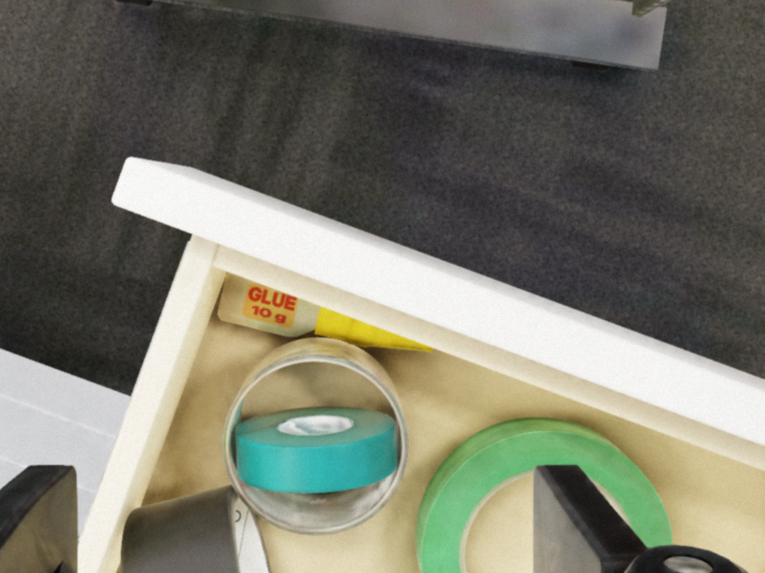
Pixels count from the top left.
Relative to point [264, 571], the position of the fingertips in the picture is higher.
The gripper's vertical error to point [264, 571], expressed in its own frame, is 136 millimetres down.
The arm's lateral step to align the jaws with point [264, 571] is 28 millimetres left.
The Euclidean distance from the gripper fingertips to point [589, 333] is 217 millimetres.
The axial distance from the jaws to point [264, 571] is 286 millimetres.
